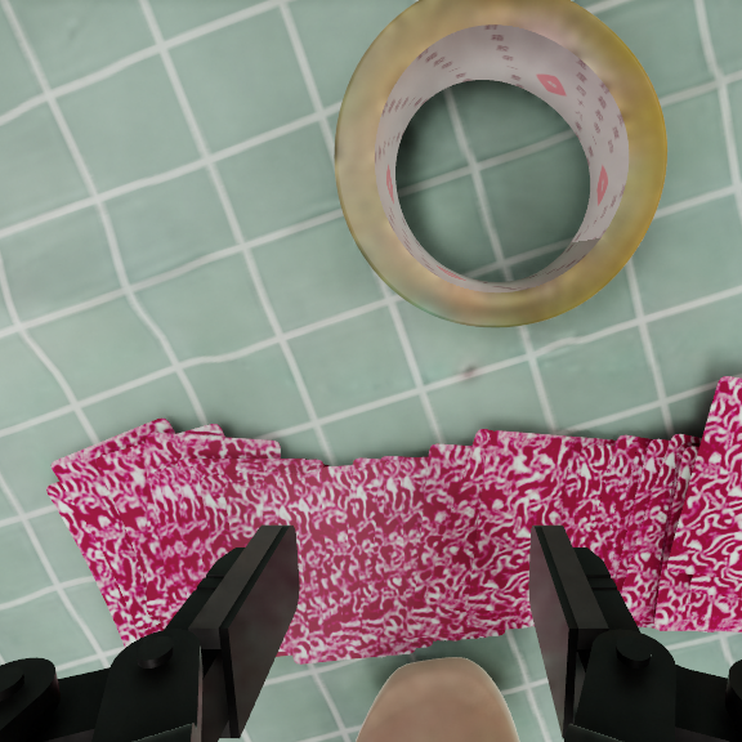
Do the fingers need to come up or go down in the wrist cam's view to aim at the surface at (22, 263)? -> up
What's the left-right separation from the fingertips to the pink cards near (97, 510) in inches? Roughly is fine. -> left: 6 inches
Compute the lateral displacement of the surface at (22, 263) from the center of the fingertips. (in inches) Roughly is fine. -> left: 6 inches
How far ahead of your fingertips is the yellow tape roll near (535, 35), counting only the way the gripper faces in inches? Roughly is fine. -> 2 inches
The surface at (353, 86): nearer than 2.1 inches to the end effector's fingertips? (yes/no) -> no
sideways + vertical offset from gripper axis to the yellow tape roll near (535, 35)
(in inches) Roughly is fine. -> right: 1 inch, then up: 5 inches
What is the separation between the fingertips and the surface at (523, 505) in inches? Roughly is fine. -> 5 inches
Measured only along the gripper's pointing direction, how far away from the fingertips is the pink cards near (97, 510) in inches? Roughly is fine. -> 4 inches
